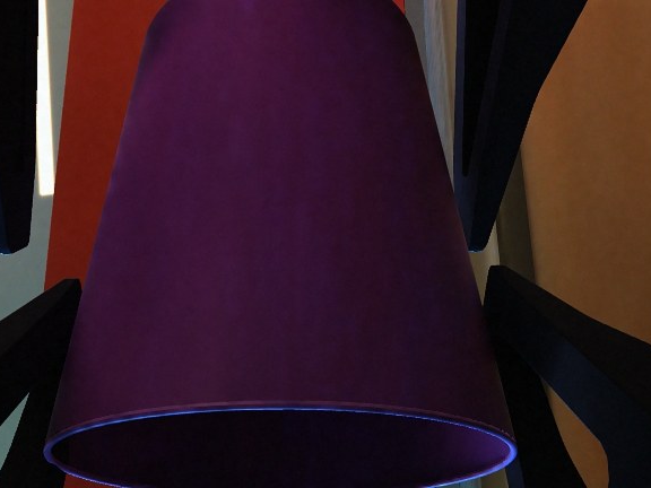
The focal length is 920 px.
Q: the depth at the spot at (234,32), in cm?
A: 15.5 cm
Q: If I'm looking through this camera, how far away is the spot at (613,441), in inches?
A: 4.5 in
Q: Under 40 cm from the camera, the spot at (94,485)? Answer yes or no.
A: No
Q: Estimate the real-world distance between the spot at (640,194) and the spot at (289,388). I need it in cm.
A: 42.4 cm
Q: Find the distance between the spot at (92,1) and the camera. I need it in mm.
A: 854 mm
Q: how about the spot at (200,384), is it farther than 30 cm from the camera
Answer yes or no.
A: No
